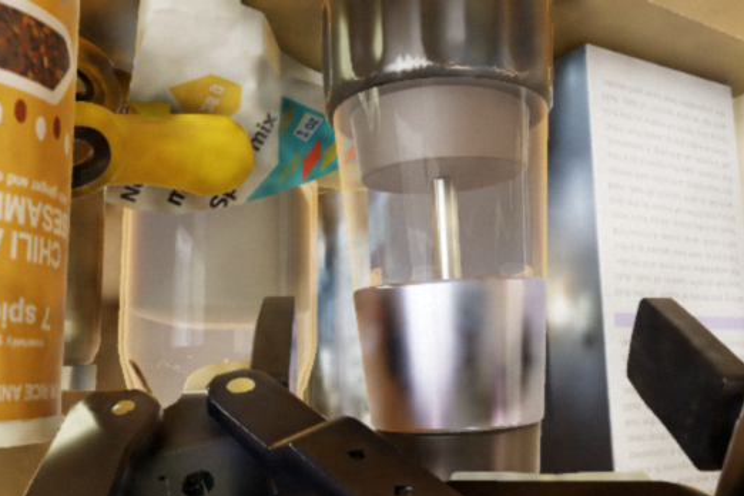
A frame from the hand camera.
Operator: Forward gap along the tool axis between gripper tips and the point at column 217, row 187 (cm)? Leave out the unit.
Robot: 6.3
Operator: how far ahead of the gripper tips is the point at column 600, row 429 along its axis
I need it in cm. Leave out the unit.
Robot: 0.7
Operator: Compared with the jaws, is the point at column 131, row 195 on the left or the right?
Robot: left
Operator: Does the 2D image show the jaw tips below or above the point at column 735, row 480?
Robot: above
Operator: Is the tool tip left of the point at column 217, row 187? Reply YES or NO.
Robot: NO
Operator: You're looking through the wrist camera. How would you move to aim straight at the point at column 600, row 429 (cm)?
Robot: 4.5 right / 4.0 down
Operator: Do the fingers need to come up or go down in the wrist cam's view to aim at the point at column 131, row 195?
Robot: up
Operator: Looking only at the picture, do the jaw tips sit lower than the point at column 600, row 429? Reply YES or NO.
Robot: NO
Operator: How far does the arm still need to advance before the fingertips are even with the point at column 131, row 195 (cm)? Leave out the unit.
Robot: 7.2
